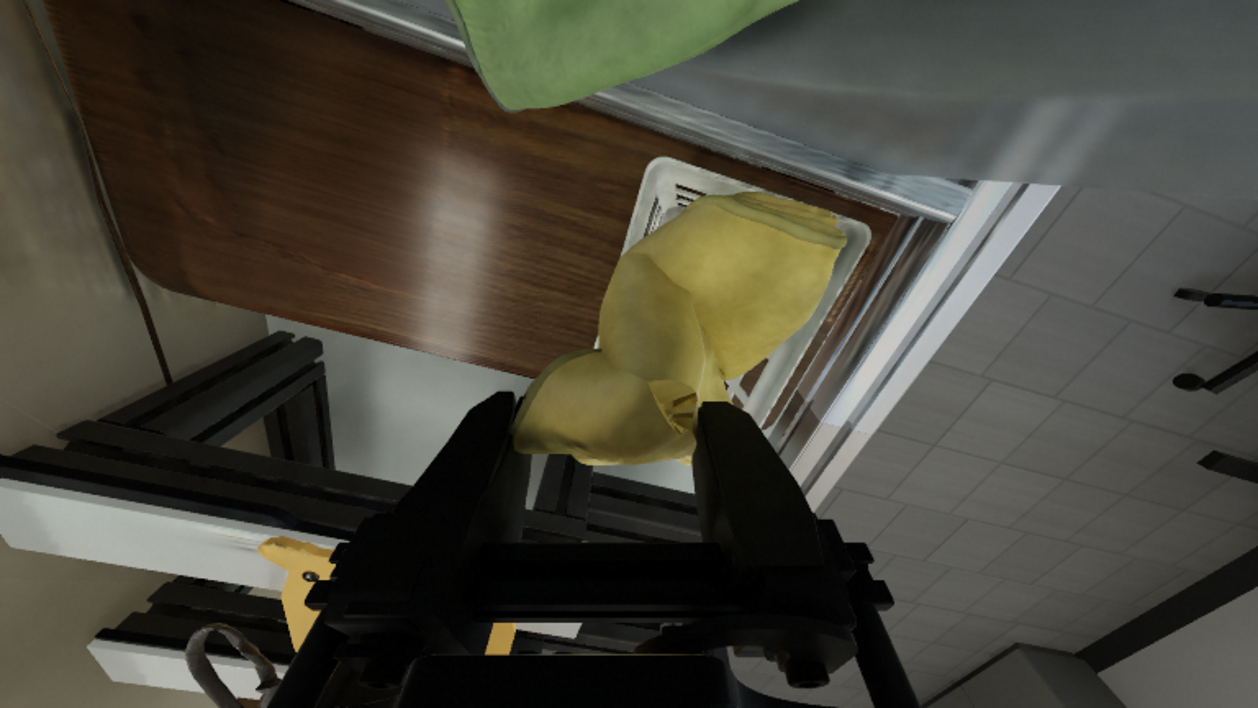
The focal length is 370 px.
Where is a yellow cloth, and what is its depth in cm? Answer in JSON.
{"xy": [683, 340], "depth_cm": 8.2}
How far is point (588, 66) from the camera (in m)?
0.08
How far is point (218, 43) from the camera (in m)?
0.18
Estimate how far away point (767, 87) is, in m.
0.10
